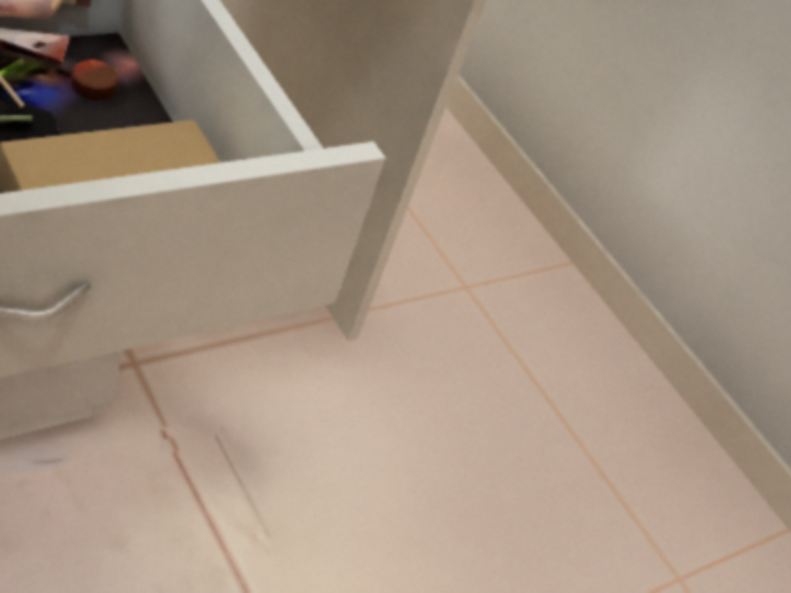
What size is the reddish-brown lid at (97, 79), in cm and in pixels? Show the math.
Actual size: about 3.8 cm
Opposite edges: (70, 79), (118, 79)
Size in the image = 118 - 70 = 48 px
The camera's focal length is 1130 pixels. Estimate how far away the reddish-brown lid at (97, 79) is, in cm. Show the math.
Distance = focal length * actual size / size in the image = 1130 * 3.8 / 48 = 89.5 cm
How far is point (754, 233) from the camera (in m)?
1.584
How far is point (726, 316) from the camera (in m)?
1.656
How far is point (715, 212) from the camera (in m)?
1.636
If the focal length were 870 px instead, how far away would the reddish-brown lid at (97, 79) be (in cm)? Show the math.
Distance = focal length * actual size / size in the image = 870 * 3.8 / 48 = 68.9 cm
